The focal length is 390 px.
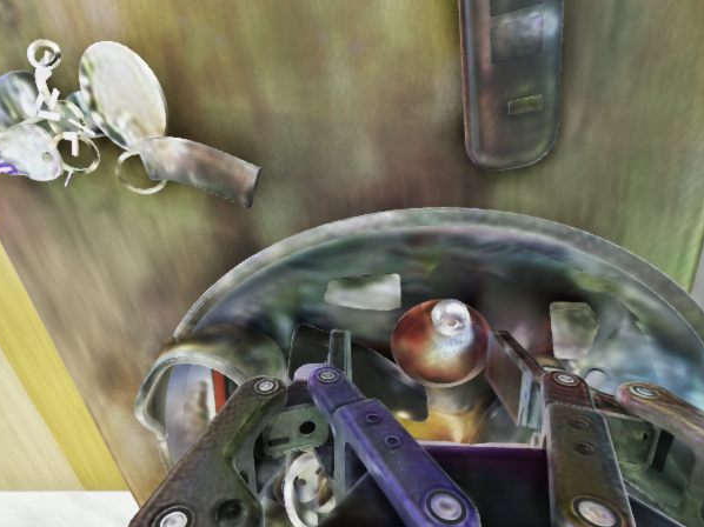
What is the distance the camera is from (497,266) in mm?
174

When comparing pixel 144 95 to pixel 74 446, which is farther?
pixel 74 446

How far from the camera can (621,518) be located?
0.066m

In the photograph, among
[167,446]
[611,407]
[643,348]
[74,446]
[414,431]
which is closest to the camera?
[611,407]

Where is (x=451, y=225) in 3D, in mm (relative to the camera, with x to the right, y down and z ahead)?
(35, -13, 141)

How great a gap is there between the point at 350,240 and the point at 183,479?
0.348 feet

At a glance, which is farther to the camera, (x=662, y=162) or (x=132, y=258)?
(x=132, y=258)

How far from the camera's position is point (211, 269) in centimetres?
20.3

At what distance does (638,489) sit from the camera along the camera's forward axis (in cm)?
10.9

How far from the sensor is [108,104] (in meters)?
0.163

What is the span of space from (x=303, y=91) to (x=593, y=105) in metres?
0.121

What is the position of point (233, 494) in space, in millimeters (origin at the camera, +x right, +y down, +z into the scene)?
(-23, 46, 72)

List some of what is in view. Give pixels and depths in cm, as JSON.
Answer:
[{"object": "reddish-brown sphere", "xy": [442, 328], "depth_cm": 16.3}, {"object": "small pale grey slab", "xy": [376, 295], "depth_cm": 18.8}, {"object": "small remote", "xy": [528, 69], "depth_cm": 15.6}]

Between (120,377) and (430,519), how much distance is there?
0.232m

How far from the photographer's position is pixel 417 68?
0.552ft

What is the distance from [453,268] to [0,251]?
51.99 inches

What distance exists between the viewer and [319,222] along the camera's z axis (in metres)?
0.192

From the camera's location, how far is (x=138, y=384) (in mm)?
232
